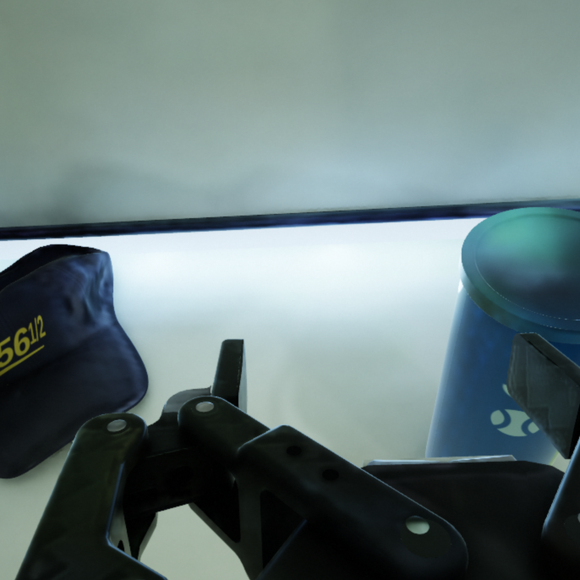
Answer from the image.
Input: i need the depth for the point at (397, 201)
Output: About 0.518 metres
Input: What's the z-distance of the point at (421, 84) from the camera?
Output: About 0.433 metres
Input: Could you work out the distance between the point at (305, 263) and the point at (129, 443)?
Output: About 0.456 metres
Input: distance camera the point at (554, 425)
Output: About 0.135 metres
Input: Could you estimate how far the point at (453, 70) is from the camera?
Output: About 0.423 metres
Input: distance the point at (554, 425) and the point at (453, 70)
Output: About 0.369 metres
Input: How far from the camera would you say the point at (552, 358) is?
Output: About 0.138 metres
